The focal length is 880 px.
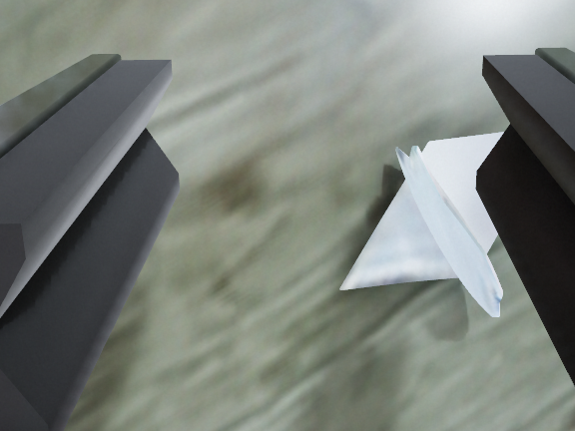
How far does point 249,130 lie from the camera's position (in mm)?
203

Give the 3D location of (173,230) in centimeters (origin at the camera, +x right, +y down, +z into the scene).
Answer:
(-2.6, 0.4, 20.4)

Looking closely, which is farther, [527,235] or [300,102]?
[300,102]

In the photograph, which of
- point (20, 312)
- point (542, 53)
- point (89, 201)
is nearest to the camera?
point (20, 312)

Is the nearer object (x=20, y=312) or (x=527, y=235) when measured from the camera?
(x=20, y=312)

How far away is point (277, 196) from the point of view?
20.3 cm

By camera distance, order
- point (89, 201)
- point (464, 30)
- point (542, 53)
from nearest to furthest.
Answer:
1. point (89, 201)
2. point (542, 53)
3. point (464, 30)

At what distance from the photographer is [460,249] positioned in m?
0.167

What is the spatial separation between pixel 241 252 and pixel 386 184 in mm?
37

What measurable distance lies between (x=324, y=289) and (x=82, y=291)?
0.391 feet

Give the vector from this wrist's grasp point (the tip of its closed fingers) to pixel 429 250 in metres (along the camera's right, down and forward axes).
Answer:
(0.026, 0.022, 0.067)

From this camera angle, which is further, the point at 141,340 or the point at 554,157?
the point at 141,340

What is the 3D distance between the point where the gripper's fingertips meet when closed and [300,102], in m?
0.072

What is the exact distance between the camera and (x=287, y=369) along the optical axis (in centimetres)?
20.3

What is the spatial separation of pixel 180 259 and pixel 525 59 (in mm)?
105

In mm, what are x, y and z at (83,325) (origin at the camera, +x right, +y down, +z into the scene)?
(-19, 10, 84)

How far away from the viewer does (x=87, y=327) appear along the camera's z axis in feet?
0.277

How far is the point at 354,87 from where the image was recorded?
7.94 inches

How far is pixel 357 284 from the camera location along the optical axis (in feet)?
0.650

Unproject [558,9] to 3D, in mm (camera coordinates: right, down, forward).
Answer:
(61, -47, 199)

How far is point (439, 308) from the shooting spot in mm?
201

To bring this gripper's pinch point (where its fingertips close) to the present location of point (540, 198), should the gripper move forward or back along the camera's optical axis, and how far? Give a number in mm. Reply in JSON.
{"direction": "back", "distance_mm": 27}

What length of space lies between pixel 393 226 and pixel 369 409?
0.139 feet

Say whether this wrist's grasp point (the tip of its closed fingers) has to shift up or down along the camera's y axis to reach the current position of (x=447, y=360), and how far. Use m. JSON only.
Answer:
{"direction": "down", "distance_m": 0.047}

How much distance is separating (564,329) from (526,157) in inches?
1.48

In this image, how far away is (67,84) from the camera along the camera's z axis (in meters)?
0.108

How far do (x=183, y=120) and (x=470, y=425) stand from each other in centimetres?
9.6
